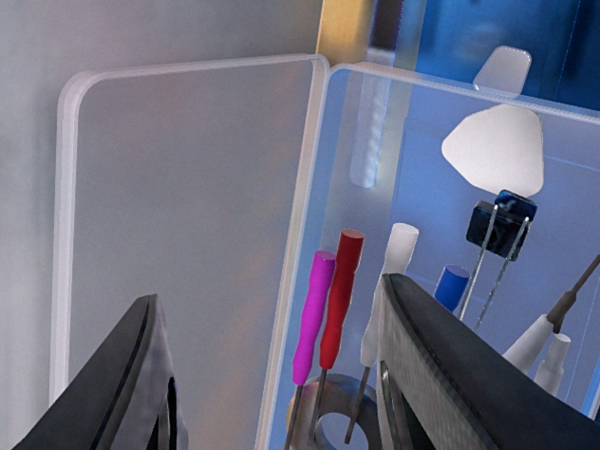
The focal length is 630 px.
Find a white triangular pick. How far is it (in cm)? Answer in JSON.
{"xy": [503, 132], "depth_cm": 19.7}
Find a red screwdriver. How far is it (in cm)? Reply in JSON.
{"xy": [341, 280], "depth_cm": 22.8}
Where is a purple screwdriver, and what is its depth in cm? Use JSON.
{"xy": [321, 281], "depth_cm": 23.2}
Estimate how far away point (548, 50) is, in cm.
19.6
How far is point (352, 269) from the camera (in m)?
0.226
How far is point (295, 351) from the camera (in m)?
0.244
